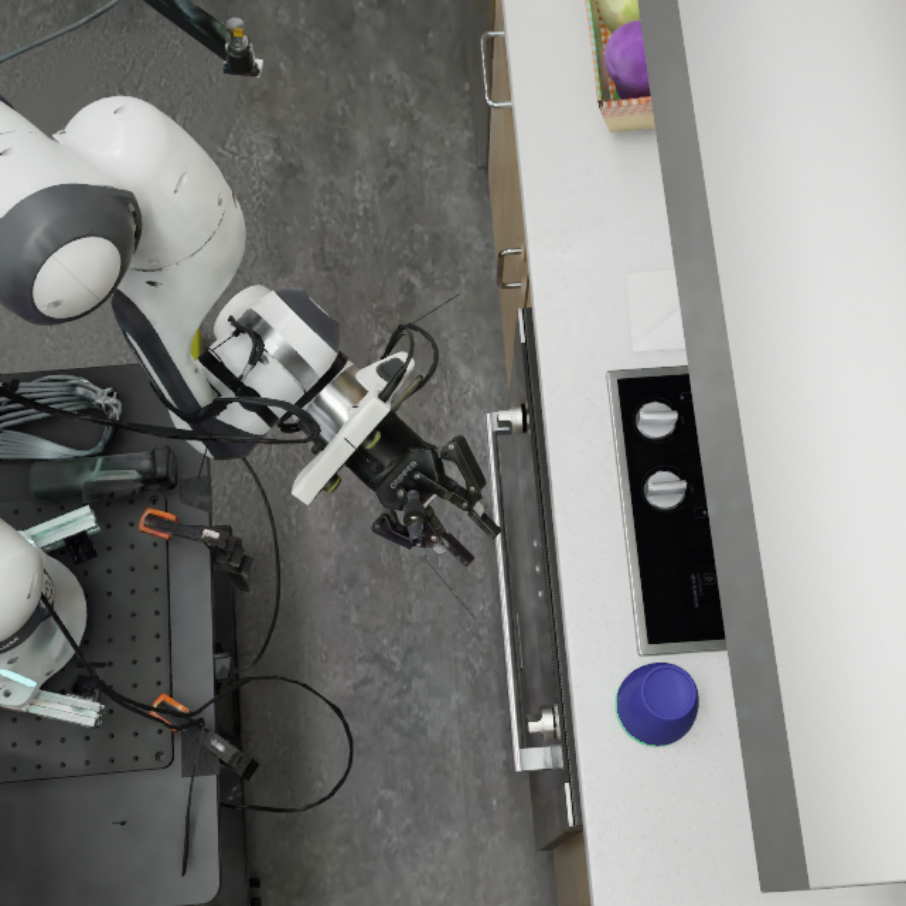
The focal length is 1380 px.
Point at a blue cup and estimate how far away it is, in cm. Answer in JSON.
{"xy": [660, 697], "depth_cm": 125.3}
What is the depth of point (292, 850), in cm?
213.8
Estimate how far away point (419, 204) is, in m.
2.492
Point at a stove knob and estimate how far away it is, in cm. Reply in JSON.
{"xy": [663, 419], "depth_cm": 140.6}
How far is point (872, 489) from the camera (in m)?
0.672
